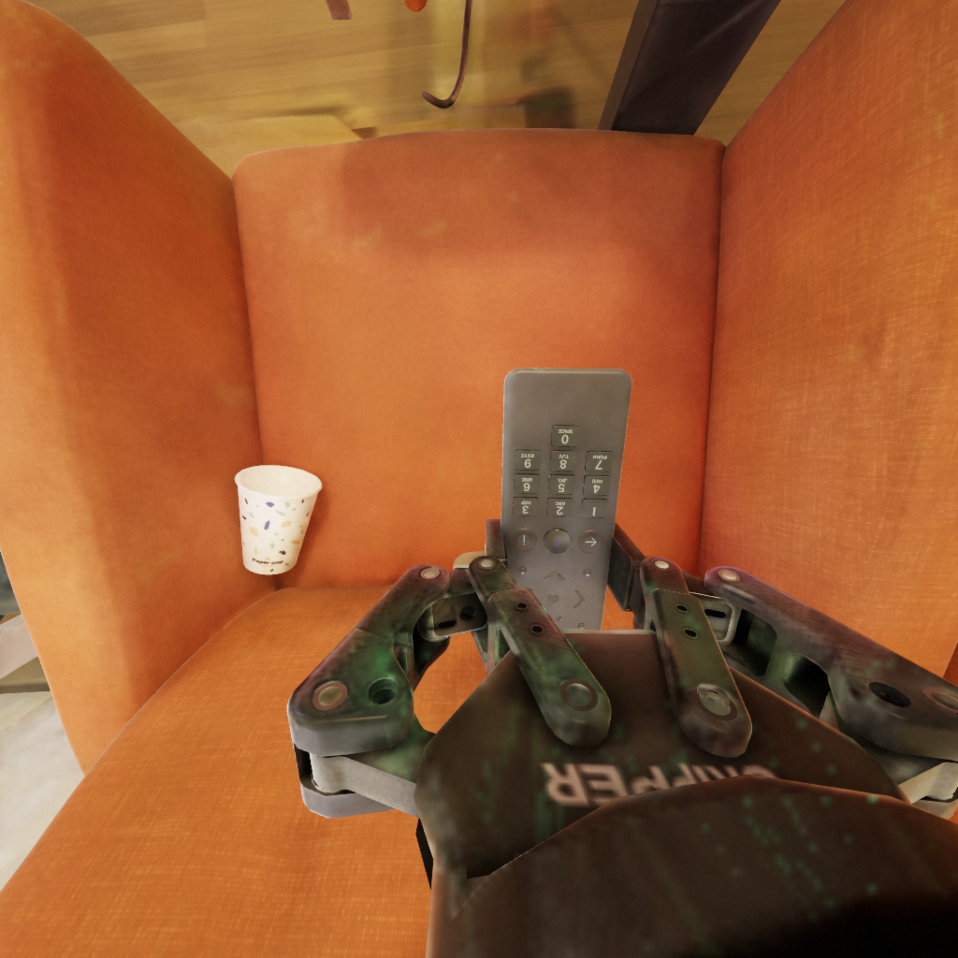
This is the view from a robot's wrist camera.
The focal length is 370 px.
Does aligning the hand with the white patterned paper cup at pixel <283, 515> involve moving right? Write 1 for yes and 0 for no.
0
How far ahead of your fingertips is the white patterned paper cup at pixel <283, 515>, counting only the way the gripper faces? [millimeters]
217 millimeters.
